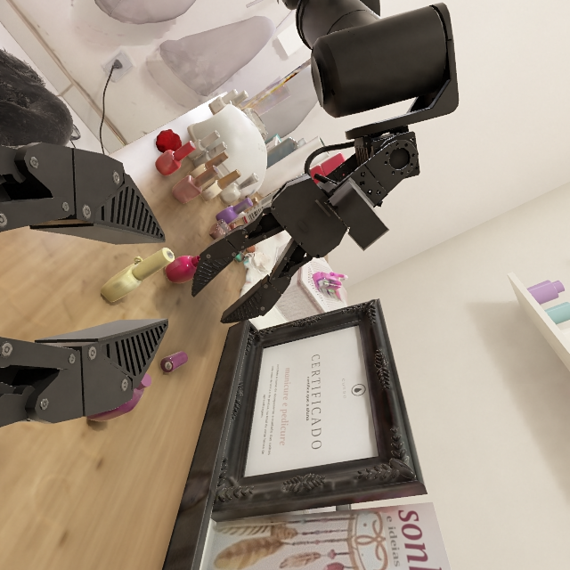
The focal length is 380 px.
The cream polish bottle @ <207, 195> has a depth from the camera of 68.0 centimetres.
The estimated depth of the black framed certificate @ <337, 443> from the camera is 37.8 centimetres.
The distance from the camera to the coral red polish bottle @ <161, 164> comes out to 59.2 centimetres.
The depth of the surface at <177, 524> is 34.8 centimetres.
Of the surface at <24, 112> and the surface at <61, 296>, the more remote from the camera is the surface at <24, 112>.
